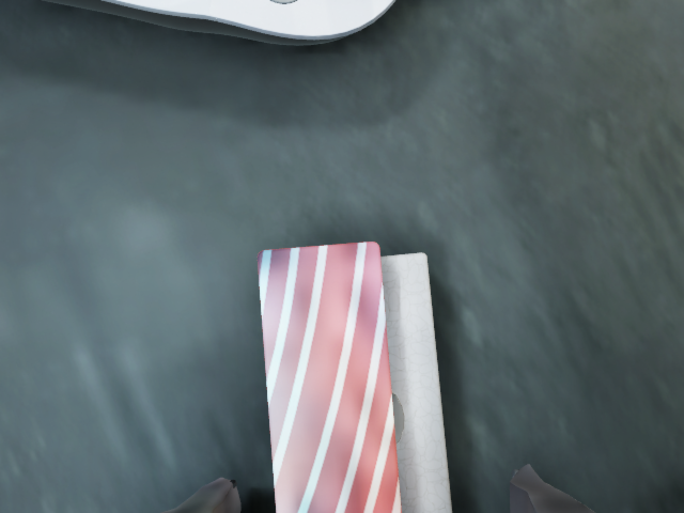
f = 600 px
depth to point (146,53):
6.4 inches.
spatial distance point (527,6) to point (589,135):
1.5 inches.
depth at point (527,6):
6.4 inches.
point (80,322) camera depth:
6.3 inches.
